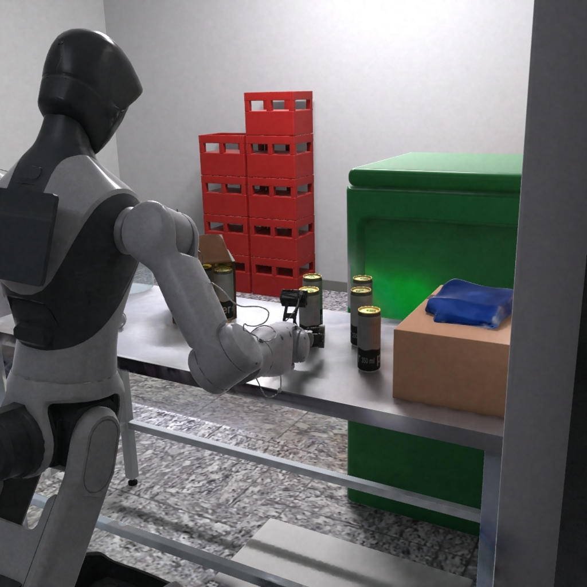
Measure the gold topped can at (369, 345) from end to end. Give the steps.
True span: about 16.2 cm
Endpoints: (369, 306), (369, 372)
Span in the image = 372 - 306 = 66 px
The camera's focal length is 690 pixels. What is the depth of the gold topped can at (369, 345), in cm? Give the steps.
Depth = focal length * true span / span in the image = 690 * 16.2 / 66 = 169.4 cm
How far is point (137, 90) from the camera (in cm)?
150.4
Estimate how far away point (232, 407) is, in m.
3.463
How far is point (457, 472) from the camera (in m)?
2.380
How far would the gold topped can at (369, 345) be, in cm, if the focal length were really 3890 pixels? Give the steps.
Depth = focal length * true span / span in the image = 3890 * 16.2 / 66 = 954.8 cm
